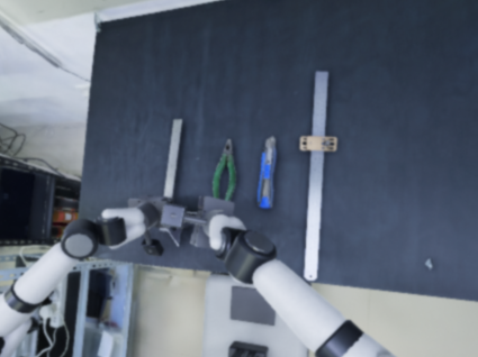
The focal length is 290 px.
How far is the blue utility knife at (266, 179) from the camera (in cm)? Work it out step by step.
Physical size ≈ 17.3 cm
Opposite edges: (264, 208), (270, 137)
Size in pixels = √((270 − 264)² + (208 − 137)²) = 71 px
Depth = focal length × physical size / size in pixels = 290 × 17.3 / 71 = 70.7 cm
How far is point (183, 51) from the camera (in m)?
0.800
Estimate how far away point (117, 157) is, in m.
0.841
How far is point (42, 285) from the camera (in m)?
0.544
